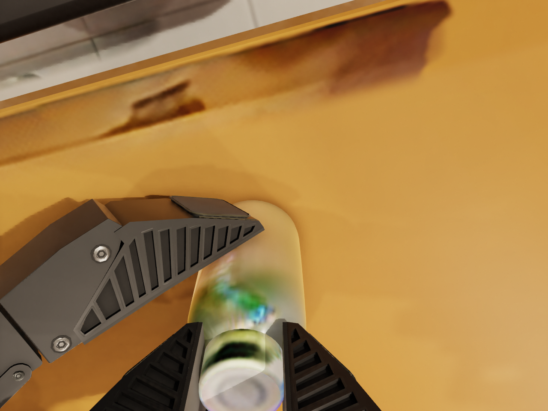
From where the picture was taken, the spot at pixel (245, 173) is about 17.5 centimetres away.
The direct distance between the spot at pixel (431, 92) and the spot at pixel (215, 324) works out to 10.6 centimetres.
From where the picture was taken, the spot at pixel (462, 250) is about 19.2 centimetres away.
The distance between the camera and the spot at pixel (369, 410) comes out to 10.3 centimetres.
